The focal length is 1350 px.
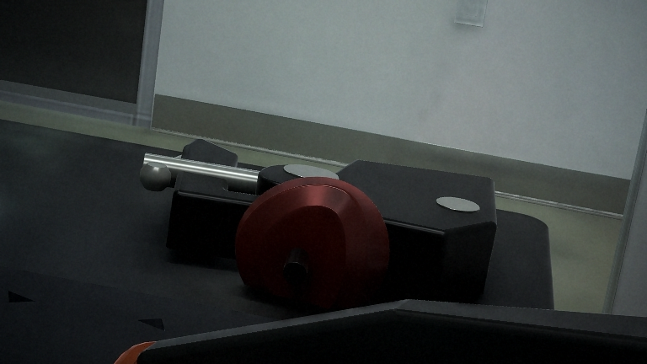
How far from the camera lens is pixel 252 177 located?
31.4 centimetres

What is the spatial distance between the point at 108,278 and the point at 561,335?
138mm

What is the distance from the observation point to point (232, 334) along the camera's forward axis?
191mm

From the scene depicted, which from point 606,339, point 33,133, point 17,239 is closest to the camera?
point 606,339

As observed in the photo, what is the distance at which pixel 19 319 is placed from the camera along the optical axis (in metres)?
0.24

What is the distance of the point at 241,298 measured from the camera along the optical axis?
0.29 metres

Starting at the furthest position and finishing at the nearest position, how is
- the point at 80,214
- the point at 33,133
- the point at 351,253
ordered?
the point at 33,133 > the point at 80,214 > the point at 351,253

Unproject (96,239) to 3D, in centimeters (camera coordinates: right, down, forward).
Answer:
(-5.3, 1.3, 31.3)

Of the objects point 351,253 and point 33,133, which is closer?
point 351,253

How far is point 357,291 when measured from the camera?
0.939 feet

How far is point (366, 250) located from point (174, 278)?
1.74 inches

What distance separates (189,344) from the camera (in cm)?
19.2

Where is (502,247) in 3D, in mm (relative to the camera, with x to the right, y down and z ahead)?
(46, 17, 349)

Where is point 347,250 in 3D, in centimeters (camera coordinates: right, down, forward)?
(0.5, 1.4, 28.1)

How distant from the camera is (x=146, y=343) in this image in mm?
207

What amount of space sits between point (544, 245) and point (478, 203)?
0.04m

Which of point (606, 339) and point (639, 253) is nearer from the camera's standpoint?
point (606, 339)

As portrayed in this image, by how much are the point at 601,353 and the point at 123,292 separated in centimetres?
10.7

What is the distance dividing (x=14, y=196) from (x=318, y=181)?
8.9cm

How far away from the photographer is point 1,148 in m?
0.37

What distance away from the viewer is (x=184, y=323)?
0.24 metres

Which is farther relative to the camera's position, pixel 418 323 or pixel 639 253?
pixel 639 253

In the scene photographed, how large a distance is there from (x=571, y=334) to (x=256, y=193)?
0.467 ft
